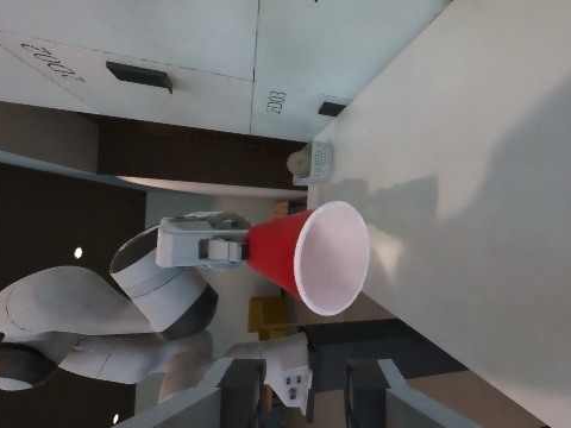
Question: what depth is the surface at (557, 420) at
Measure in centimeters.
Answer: That's 15.0 cm.

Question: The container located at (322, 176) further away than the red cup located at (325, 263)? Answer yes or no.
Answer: Yes.

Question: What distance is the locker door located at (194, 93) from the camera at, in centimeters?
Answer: Close to 61.8 cm.

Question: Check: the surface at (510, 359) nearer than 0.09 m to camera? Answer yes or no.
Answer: No.

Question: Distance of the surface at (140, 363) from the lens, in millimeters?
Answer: It's roughly 665 mm from the lens.

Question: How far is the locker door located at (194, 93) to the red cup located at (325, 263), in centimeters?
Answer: 54.9 cm

